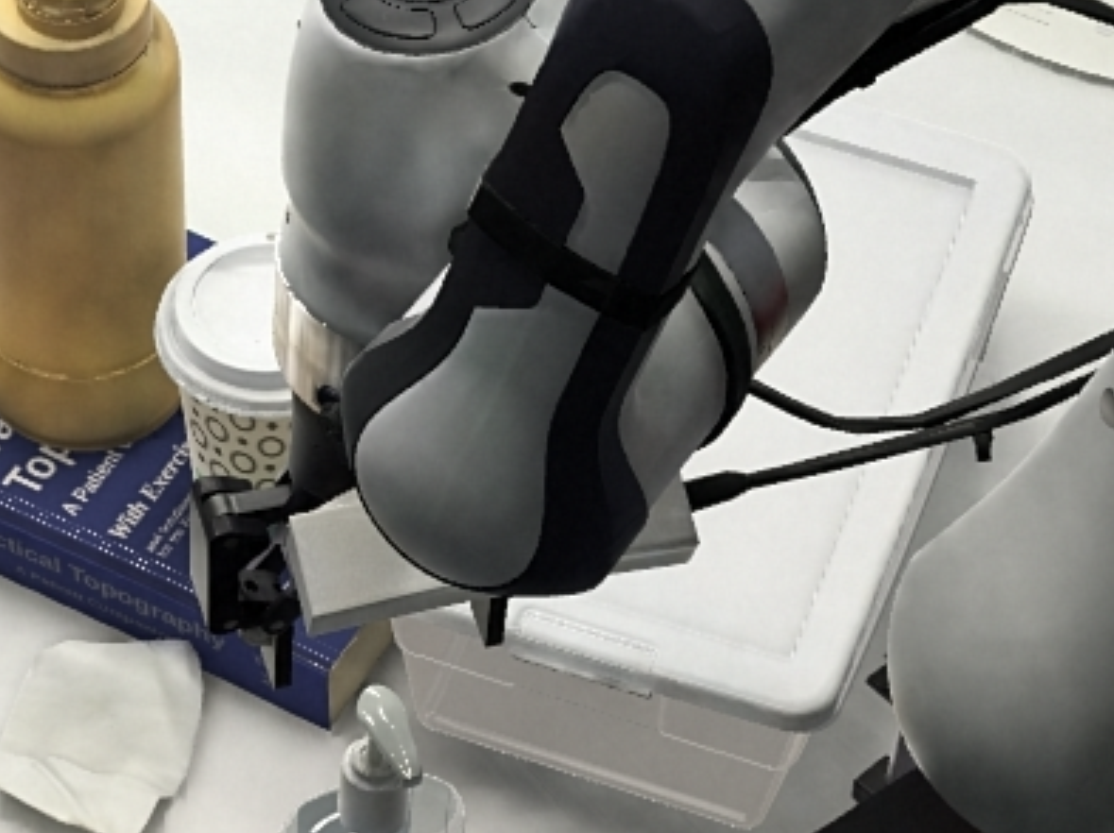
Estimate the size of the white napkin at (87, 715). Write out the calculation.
True size ~ 8.1 cm
Edges: (20, 688), (189, 758)
Apparent size = sqrt((189 - 20)**2 + (758 - 688)**2) = 183 px
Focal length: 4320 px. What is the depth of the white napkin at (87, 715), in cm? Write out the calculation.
Distance = focal length * true size / apparent size = 4320 * 8.1 / 183 = 191.2 cm
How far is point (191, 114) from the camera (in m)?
2.055
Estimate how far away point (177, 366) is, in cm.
174.3
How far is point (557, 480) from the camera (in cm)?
126.6
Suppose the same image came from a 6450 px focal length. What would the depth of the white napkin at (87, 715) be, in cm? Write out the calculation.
Distance = focal length * true size / apparent size = 6450 * 8.1 / 183 = 285.5 cm
